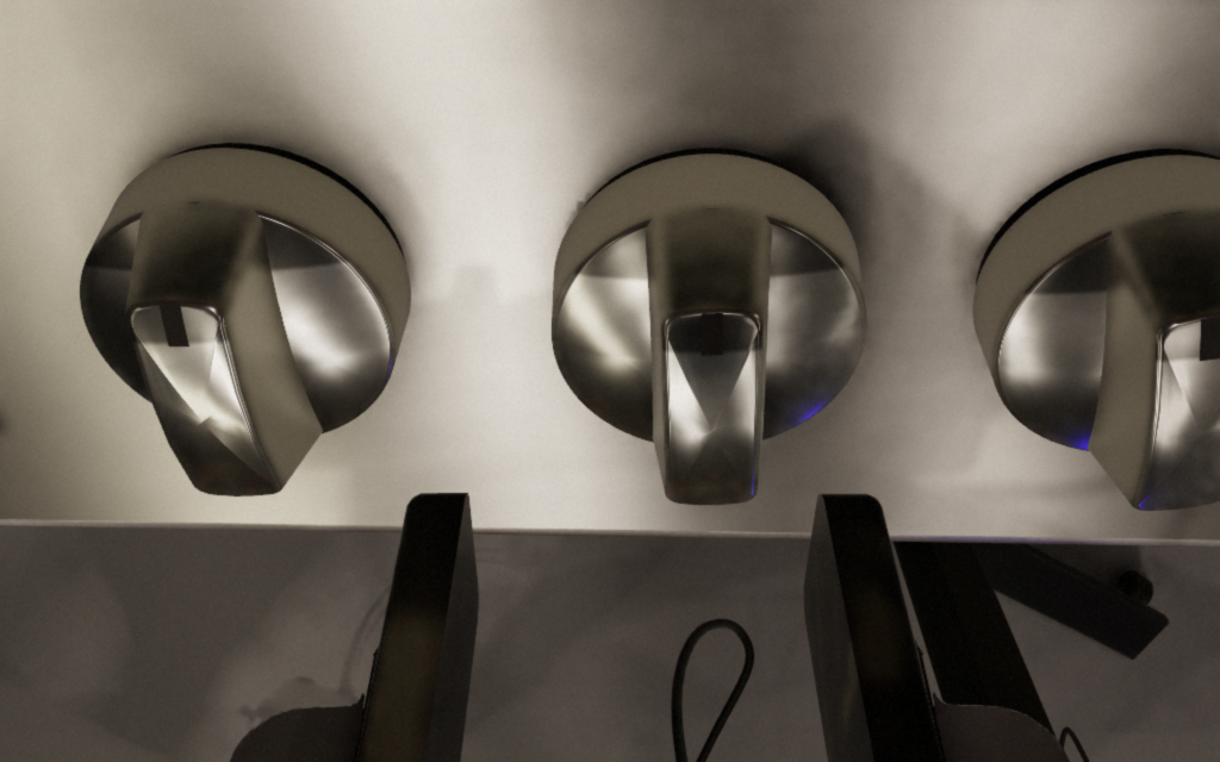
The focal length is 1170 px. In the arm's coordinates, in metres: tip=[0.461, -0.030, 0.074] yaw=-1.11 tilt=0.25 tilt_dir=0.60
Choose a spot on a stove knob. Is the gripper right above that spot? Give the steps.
Stove knob: at (179, 307)
Where the gripper would land: (645, 374)
Error right in the picture ≈ -0.063 m
Error up in the picture ≈ 0.020 m
Picture right, in the arm's axes = (cos(yaw), sin(yaw)) = (cos(-1.11), sin(-1.11)) = (0.445, -0.896)
Picture up, in the arm's axes = (-sin(yaw), cos(yaw)) = (0.896, 0.445)
Move = error right × picture right + error up × picture up = -0.063 × (0.445, -0.896) + 0.020 × (0.896, 0.445) = (-0.010, 0.065) m
Goal = tip + move = (0.461, -0.030) + (-0.010, 0.065) = (0.451, 0.035) m
Distance to move = √((-0.010)² + 0.065²) = 0.066 m
Lined up (within 0.02 m)? 0.066 ≥ 0.02, so no
